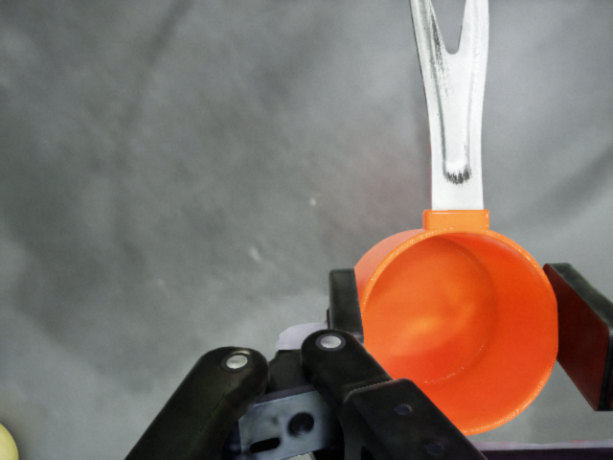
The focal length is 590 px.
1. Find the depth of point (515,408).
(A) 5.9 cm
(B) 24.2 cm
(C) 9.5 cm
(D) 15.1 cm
(D) 15.1 cm
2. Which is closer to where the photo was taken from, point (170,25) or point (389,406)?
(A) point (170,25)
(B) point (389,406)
(B) point (389,406)
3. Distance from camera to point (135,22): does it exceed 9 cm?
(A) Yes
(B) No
(A) Yes
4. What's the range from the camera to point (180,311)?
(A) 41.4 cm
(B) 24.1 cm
(B) 24.1 cm
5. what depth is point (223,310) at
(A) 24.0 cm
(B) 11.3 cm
(A) 24.0 cm
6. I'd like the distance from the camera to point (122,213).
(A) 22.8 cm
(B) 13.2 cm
(A) 22.8 cm
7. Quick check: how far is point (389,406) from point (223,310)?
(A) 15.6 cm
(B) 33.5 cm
(A) 15.6 cm
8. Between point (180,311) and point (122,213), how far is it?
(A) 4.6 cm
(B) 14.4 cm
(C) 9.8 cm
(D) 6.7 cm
(A) 4.6 cm
